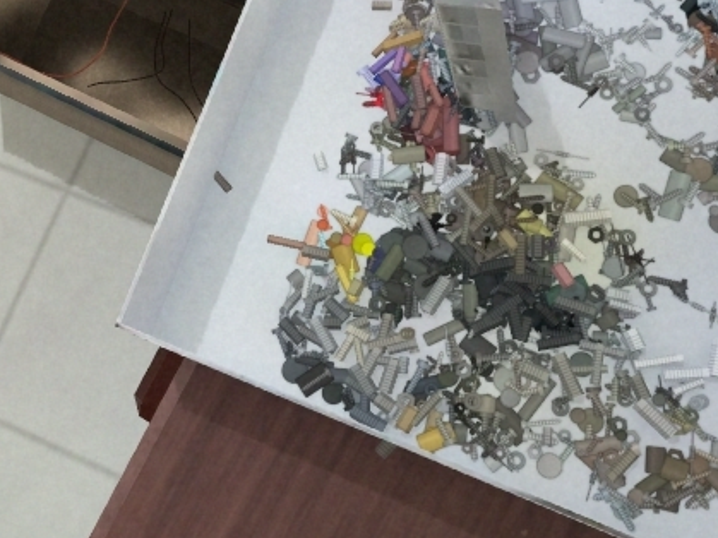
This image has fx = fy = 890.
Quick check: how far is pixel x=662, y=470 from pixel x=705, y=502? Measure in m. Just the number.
0.018
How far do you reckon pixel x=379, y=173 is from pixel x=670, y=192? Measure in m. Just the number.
0.115
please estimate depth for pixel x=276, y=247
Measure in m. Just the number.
0.369
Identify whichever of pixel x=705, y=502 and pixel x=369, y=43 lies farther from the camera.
pixel x=369, y=43
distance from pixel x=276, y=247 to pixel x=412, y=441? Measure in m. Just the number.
0.096
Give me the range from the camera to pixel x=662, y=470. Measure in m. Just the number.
0.335
